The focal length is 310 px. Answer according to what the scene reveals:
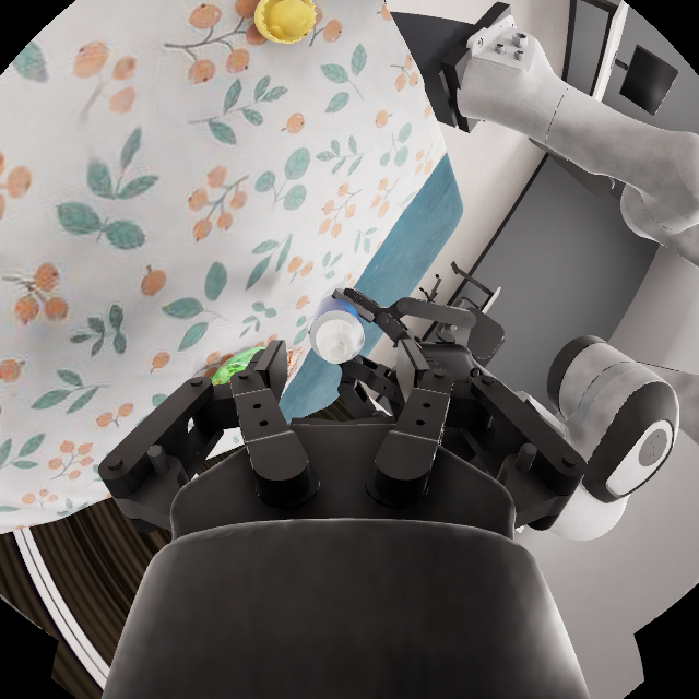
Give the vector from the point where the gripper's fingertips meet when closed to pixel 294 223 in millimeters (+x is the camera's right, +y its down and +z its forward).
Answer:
(-57, -143, 157)

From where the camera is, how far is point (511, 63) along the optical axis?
0.779 feet

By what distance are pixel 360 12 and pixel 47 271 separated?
0.330m

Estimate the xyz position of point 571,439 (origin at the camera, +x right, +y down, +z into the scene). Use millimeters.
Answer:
(182, 74, 197)

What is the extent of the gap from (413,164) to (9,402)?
0.570 meters

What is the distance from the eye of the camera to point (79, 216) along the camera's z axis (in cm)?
13.2

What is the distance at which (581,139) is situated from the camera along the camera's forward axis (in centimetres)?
24.5

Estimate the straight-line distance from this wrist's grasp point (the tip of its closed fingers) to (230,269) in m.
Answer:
0.195

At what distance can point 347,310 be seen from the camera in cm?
20.3

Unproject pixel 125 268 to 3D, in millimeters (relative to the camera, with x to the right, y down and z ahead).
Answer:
(-176, -64, 189)

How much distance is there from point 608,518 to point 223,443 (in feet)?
1.931

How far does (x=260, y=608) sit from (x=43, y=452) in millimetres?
366

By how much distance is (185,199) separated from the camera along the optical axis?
0.638 ft

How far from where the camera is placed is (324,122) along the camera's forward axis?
0.239m

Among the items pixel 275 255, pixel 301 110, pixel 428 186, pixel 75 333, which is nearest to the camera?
pixel 75 333

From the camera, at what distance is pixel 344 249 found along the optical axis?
42.7 centimetres

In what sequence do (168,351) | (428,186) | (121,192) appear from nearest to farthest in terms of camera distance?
(121,192) < (168,351) < (428,186)

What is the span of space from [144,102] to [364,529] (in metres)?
0.236

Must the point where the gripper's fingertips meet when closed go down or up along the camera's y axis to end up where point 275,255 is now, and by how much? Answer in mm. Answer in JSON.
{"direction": "up", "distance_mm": 110}

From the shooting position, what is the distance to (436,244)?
0.723 metres

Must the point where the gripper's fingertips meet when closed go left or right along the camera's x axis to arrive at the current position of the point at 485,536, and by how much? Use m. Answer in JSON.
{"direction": "right", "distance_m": 0.020}

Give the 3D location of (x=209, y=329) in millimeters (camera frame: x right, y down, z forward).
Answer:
(-156, -23, 316)

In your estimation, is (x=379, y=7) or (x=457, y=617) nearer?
(x=457, y=617)

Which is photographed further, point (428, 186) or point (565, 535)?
point (428, 186)

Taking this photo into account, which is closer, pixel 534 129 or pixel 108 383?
pixel 108 383

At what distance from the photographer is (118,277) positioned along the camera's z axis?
189 mm

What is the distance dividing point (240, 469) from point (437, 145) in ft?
1.716
